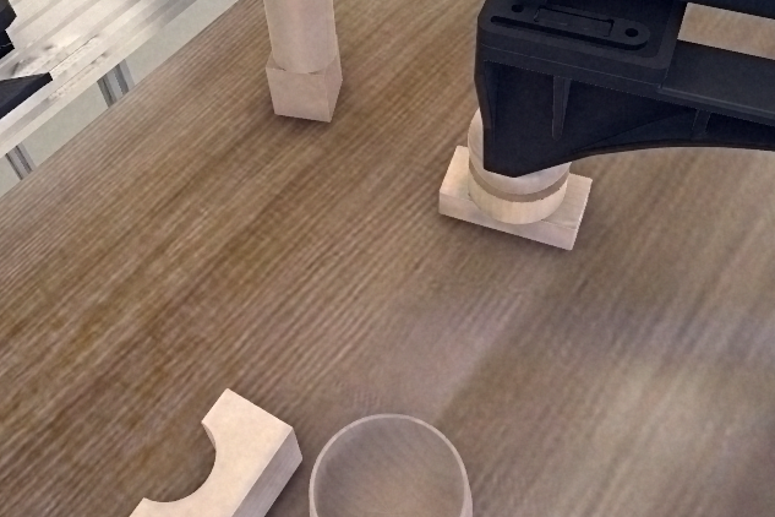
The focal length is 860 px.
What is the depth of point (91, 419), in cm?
33.6
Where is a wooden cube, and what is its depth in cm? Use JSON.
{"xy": [288, 90], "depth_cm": 40.7}
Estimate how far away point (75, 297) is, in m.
0.370
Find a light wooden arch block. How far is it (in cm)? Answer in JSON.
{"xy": [268, 446], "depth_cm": 29.2}
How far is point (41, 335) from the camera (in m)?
0.360
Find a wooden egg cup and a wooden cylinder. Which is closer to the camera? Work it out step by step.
Wooden egg cup: pixel (372, 509), depth ~ 27.2 cm
Wooden cylinder: pixel (309, 27), depth ~ 37.5 cm
Comparison: 27.2 < 37.5
Closer: wooden egg cup
